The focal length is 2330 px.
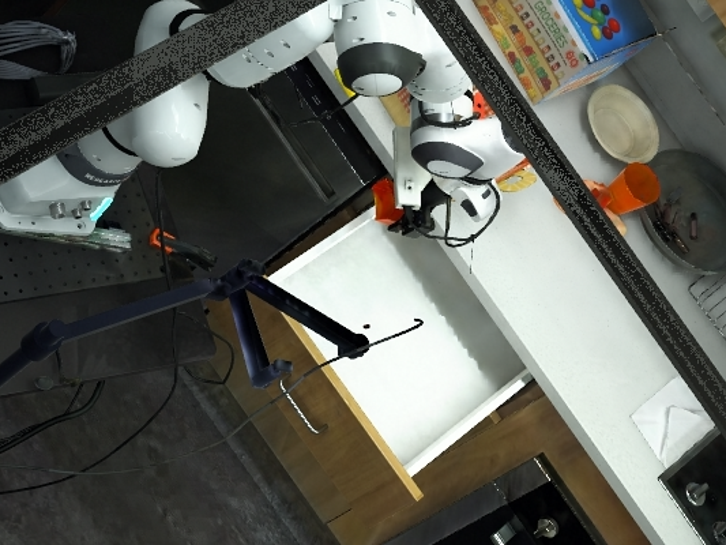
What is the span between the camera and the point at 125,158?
3383 mm

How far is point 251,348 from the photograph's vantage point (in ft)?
10.701

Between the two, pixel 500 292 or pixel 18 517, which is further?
pixel 18 517

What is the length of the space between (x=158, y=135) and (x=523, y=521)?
3.841 feet

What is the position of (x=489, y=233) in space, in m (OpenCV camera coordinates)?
(0.213, -0.065, 3.906)

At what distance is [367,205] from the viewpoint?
13.198ft

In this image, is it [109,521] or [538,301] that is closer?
[538,301]

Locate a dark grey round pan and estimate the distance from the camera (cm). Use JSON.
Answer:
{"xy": [719, 236], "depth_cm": 418.7}

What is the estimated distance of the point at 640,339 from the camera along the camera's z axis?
3.998 m

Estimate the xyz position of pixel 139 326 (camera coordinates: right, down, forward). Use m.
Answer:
(-0.344, 0.083, 3.582)

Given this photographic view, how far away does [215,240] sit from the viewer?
422.7 centimetres

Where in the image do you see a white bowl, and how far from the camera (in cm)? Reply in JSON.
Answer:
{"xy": [639, 142], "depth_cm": 416.8}

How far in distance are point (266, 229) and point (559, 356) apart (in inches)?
23.25

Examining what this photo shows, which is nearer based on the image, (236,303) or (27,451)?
(236,303)

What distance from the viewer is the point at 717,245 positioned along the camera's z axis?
4.172 metres

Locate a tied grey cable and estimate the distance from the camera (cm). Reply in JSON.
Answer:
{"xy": [48, 37], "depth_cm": 367.6}

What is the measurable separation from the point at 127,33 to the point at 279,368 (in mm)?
1105

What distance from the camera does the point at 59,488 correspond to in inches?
168.69

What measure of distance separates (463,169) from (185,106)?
48.7cm

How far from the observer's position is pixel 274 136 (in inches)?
156.79
